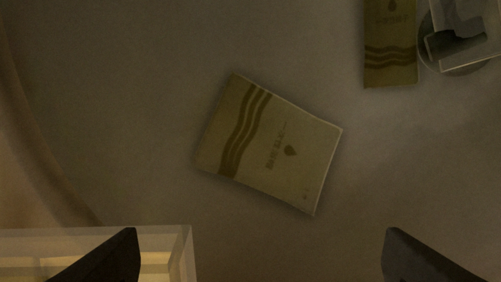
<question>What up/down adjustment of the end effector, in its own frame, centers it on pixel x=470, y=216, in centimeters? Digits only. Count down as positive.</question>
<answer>+8.7</answer>
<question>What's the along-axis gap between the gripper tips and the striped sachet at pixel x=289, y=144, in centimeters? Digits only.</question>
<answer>16.9</answer>
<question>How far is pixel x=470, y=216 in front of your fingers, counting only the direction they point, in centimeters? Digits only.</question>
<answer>12.4</answer>
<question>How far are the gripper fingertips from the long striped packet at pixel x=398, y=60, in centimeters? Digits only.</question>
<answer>24.8</answer>
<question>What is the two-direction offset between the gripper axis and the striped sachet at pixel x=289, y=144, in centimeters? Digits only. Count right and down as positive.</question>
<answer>+2.5, +5.7</answer>
